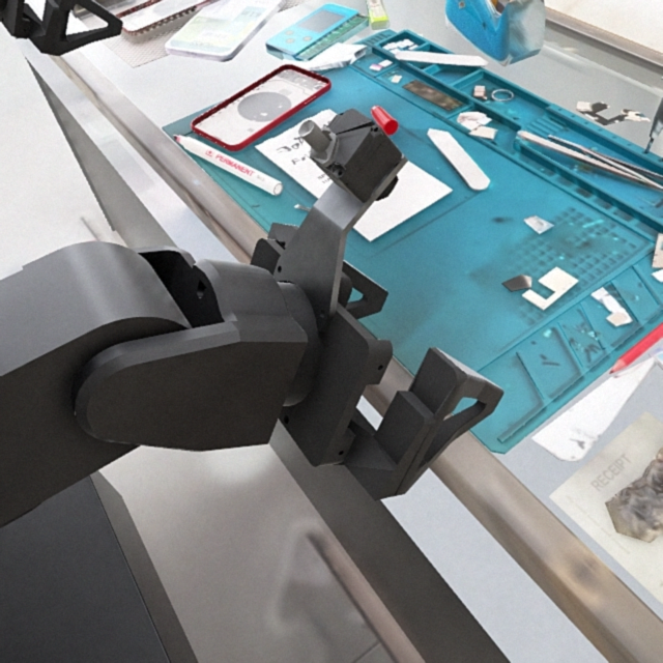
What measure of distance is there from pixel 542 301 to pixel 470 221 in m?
0.099

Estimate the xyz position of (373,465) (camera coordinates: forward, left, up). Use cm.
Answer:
(25.1, -1.8, -5.7)

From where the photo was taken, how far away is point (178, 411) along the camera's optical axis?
21.2cm

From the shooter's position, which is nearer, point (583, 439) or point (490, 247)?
point (583, 439)

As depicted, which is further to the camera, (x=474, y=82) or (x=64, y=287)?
(x=474, y=82)

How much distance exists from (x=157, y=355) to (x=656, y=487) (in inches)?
11.42

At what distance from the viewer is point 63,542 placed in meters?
0.918

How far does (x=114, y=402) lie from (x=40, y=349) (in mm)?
28

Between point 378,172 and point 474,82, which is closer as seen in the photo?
point 378,172

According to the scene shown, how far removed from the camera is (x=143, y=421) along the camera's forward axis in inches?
8.11

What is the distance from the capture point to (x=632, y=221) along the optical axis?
0.468m

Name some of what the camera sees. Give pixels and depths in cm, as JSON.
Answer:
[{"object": "cream shield plate", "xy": [555, 282], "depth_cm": 43.2}, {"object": "white marker", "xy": [200, 150], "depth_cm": 55.8}, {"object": "screen protector package", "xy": [197, 38], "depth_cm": 70.2}]

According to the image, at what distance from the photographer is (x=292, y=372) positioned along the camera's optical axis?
232 mm

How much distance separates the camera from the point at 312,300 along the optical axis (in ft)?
0.834

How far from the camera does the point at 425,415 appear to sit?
0.237m

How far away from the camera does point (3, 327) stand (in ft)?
0.645

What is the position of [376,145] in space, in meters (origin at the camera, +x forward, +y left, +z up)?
(0.225, -0.017, 0.071)

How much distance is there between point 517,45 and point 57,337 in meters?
0.587
